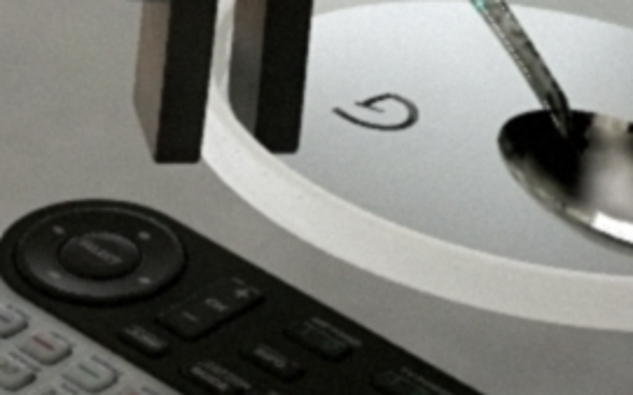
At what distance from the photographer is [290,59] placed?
20.34 inches

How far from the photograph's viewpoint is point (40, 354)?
518 millimetres

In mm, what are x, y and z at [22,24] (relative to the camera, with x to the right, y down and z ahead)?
(-59, -35, 685)

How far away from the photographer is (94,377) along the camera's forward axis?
1.685ft

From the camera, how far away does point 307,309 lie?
532mm

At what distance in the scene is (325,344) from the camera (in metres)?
0.523

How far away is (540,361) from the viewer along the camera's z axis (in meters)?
0.584

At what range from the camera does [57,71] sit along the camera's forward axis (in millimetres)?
668

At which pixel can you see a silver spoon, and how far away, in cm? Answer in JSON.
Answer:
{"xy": [610, 167], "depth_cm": 53.6}

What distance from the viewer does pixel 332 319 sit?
53.1 centimetres

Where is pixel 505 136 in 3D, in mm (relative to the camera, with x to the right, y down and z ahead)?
(29, -9, 528)
